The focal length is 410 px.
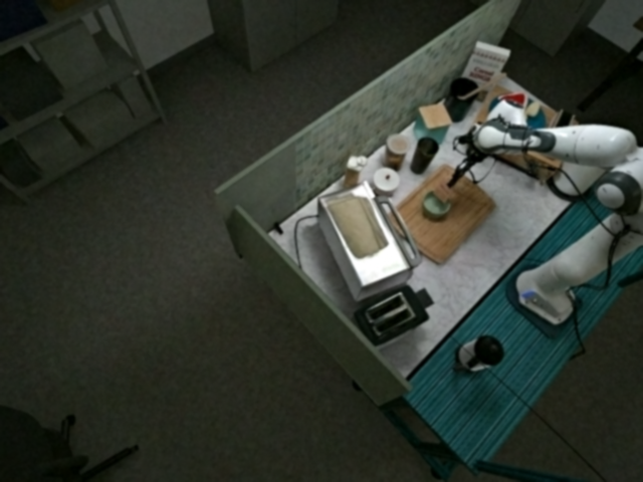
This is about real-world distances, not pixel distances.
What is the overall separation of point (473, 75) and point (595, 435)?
200.9cm

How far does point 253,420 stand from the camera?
2.167m

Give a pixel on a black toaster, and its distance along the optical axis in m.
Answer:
(379, 319), 1.362 m

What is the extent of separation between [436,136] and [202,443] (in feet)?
6.263

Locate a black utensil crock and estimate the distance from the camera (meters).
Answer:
(452, 104), 1.881 meters

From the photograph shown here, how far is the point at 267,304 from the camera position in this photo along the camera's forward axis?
2.426m

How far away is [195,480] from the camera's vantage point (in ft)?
6.697

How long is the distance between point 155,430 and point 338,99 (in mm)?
2482

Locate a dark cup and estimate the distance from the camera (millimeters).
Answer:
[423,155], 1688 millimeters

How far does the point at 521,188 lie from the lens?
1.824 meters

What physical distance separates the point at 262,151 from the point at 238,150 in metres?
0.168

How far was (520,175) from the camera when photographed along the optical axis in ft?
6.080

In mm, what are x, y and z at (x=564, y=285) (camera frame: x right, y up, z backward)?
(835, -154, -1408)

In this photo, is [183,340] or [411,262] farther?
[183,340]

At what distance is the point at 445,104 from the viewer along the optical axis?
1922 mm

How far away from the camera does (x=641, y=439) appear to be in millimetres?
2224

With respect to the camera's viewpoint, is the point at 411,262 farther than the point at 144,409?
No

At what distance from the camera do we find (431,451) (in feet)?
5.932

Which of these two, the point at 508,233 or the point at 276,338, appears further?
the point at 276,338

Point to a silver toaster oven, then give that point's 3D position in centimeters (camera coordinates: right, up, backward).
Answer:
(374,268), at (18.2, -9.5, -141.2)

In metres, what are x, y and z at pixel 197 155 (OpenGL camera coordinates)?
(-0.860, 0.596, -2.835)
